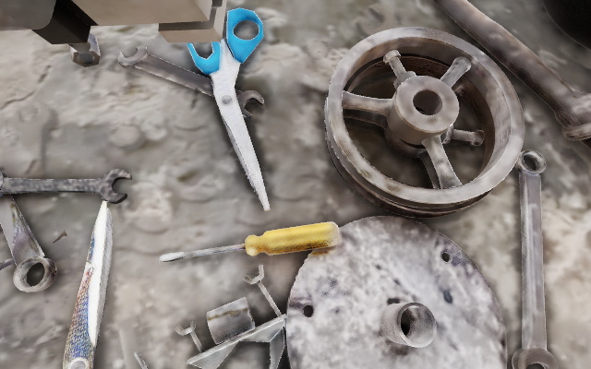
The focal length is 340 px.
Let me know the depth of the blue-handled scissors @ <223, 61>.

The camera is 11.4 in from the blue-handled scissors @ <223, 61>.

Which is closer: the spoked wheel @ <412, 93>, the short metal sleeve @ <240, 313>?

The short metal sleeve is in front.

Does the gap between the lens and the rusty metal rod @ <499, 39> exceed 25 in? Write 1 for yes and 0 for no.

0

Is the grey metal bracket @ <212, 354> nearer the camera than the spot at <473, 174> is? Write 1 for yes and 0 for no.

1

The short metal sleeve @ <240, 313> to the blue-handled scissors @ <223, 61>, how far?

About 8.0 in.

Give the depth of the spot at <94, 284> relative to the camera.

Roughly 8.9 in.

